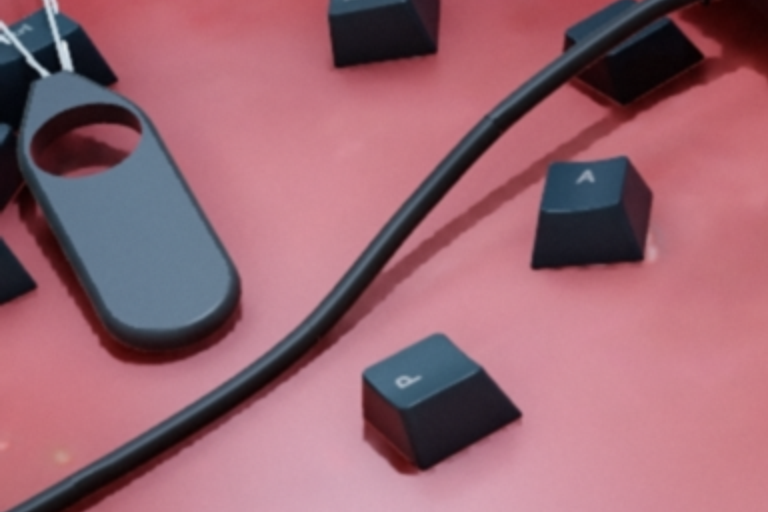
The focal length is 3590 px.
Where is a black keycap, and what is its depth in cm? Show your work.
Position in the image: (453, 417)
Endpoints: (404, 348), (461, 450)
Span in the image = sqrt((461 - 404)^2 + (450 - 348)^2) = 117 px
Physical span ≈ 1.8 cm
Distance = focal length * physical span / span in the image = 3590 * 1.8 / 117 = 55.2 cm
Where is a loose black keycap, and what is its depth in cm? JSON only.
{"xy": [581, 227], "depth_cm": 55.9}
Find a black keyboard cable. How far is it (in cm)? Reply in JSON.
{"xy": [201, 413], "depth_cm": 54.0}
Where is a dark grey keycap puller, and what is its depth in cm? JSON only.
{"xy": [149, 211], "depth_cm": 57.7}
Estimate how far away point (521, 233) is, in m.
0.571
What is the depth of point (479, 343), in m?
0.550
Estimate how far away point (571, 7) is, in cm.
62.3
